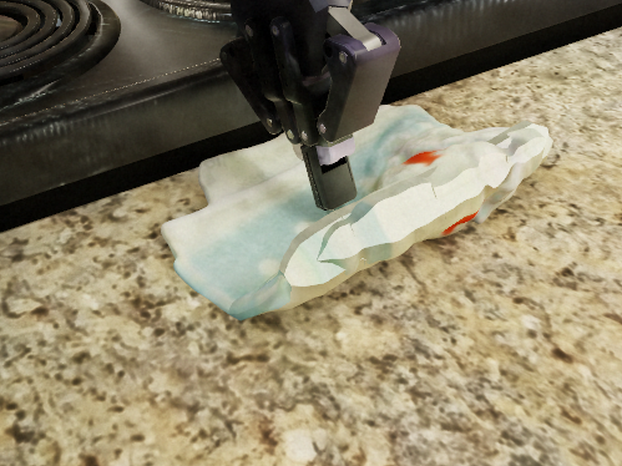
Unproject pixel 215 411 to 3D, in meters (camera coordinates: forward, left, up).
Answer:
(0.337, 0.042, -0.078)

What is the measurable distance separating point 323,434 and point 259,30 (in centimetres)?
19.4

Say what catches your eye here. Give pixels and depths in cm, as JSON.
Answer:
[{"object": "stove coil", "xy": [0, 50], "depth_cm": 48.9}]

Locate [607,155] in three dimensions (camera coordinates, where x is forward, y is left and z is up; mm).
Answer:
(477, -181, 48)

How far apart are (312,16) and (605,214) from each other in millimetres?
205

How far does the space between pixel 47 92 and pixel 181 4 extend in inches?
5.12

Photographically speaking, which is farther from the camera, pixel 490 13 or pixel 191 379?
pixel 490 13

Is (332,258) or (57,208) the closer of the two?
(332,258)

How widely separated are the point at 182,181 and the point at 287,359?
15.9 centimetres

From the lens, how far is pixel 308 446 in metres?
0.322

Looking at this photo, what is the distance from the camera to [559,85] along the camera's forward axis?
1.785 feet

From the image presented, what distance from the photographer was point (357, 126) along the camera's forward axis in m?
0.373

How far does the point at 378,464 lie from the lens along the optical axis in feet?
1.034

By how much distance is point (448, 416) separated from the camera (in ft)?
1.089

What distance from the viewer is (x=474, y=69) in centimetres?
56.9

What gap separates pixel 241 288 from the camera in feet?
1.281

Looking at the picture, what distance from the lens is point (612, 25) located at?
2.036ft

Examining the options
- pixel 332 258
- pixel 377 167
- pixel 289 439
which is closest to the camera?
pixel 289 439
